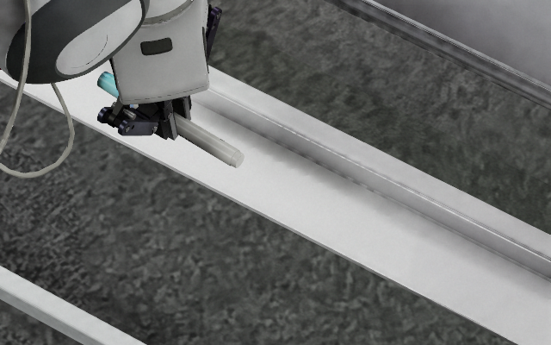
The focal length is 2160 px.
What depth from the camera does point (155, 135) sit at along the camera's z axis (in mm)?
1805

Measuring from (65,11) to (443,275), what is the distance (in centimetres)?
48.5

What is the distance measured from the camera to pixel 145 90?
148.0cm

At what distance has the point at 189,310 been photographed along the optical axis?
2.499 m

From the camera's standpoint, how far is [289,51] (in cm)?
275.6

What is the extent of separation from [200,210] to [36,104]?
257 mm

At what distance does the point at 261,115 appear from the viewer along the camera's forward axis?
179.9 cm

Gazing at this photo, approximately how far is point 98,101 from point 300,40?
96.7 centimetres

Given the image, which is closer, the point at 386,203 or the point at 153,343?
the point at 386,203

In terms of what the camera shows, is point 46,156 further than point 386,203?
Yes

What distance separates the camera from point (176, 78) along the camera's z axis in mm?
1480

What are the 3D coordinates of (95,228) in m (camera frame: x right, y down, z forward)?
(-0.213, 0.067, 2.563)

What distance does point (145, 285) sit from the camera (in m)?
2.517

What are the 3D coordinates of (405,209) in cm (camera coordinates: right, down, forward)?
(10.7, 3.0, 177.4)

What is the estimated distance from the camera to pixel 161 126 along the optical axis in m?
1.662

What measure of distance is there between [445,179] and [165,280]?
1.236 ft

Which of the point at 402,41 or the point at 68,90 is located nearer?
the point at 68,90
